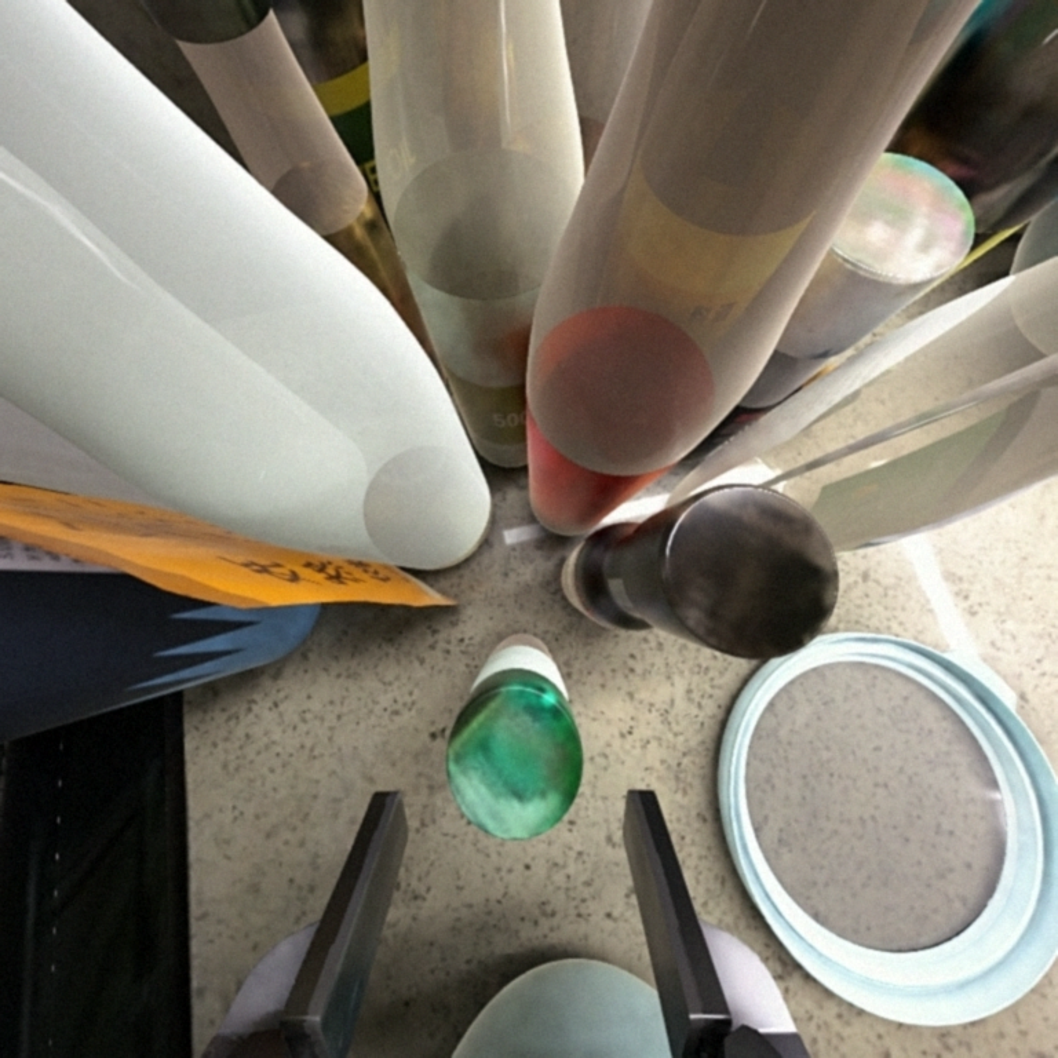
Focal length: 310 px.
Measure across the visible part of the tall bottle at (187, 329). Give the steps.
True size ≈ 5.4 cm
Endpoints: (78, 449), (293, 214)
Size in the image = √((293 − 78)² + (449 − 214)²) = 319 px
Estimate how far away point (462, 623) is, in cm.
20.6
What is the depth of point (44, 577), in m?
0.091
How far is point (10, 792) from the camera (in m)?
0.141
